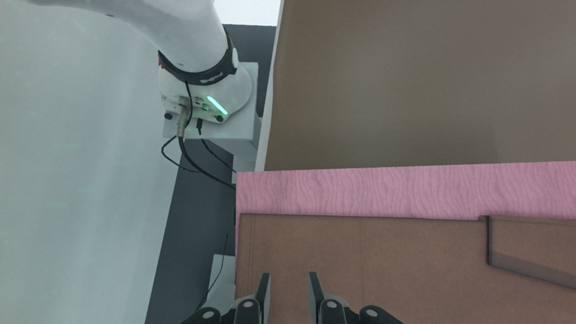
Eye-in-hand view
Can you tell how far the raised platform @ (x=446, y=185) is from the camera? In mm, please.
Roughly 222 millimeters.

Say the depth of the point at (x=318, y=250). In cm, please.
That's 21.2 centimeters.

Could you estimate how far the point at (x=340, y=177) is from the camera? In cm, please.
Close to 22.8 centimeters.

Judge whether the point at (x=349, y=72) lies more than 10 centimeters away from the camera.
yes

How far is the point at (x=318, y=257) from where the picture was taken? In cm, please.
Roughly 21.1 centimeters.

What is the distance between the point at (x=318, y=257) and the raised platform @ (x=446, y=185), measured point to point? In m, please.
Roughly 0.176 meters in a straight line.

